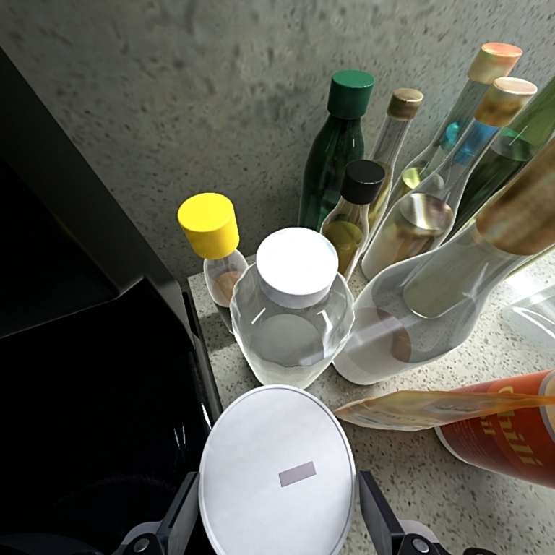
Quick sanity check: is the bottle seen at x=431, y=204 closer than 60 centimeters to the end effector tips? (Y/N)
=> Y
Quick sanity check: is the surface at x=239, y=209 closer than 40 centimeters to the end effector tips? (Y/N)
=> Y
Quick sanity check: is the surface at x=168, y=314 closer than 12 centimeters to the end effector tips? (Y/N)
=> N
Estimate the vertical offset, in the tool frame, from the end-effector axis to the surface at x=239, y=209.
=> 21.9 centimeters up
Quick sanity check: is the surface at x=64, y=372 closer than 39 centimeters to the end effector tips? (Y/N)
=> Y
